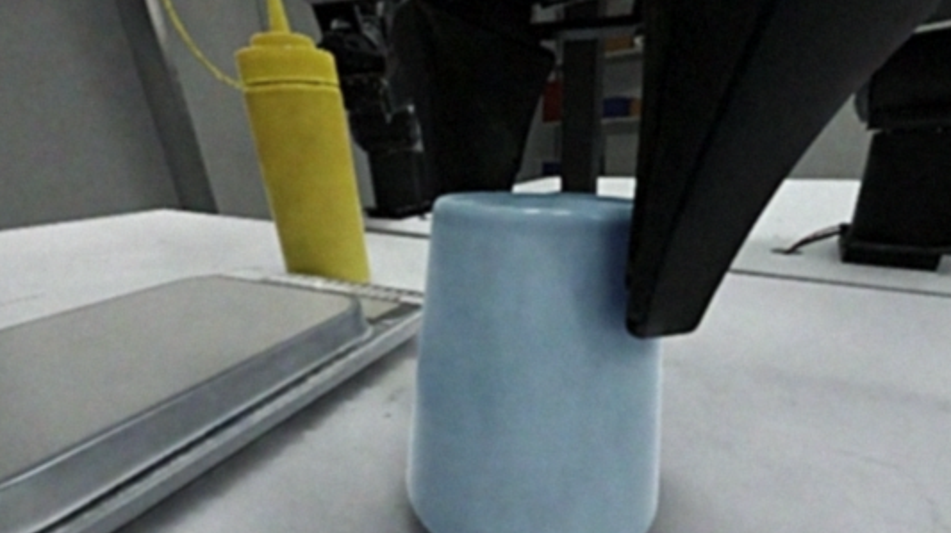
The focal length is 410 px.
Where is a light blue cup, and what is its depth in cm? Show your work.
Position in the image: (491, 425)
Edges: (415, 379), (660, 388)
Apparent span = sqrt((660 - 415)^2 + (388 - 379)^2) = 245 px
Actual span: about 5.8 cm
Depth = focal length * actual span / apparent span = 410 * 5.8 / 245 = 9.7 cm
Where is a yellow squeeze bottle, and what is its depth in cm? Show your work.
Position in the image: (305, 164)
Edges: (266, 191), (355, 176)
Apparent span = sqrt((355 - 266)^2 + (191 - 176)^2) = 90 px
Actual span: about 6.1 cm
Depth = focal length * actual span / apparent span = 410 * 6.1 / 90 = 27.8 cm
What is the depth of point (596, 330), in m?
0.083
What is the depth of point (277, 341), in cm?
15.8
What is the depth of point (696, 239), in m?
0.072
